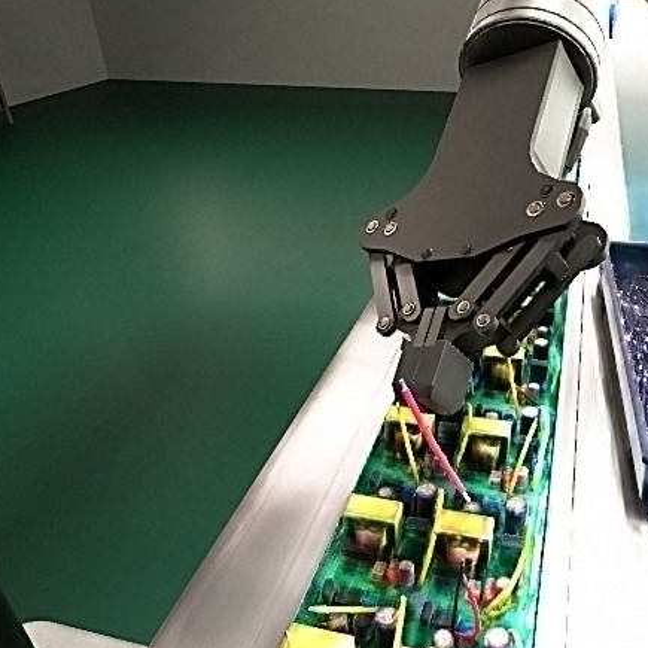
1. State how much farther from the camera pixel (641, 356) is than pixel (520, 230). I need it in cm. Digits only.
15.2
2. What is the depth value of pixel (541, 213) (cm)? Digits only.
18.6
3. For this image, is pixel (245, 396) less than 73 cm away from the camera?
No
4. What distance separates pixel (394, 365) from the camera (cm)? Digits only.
39.7
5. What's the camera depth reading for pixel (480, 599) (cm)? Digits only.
25.6
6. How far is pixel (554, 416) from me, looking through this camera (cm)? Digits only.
34.7
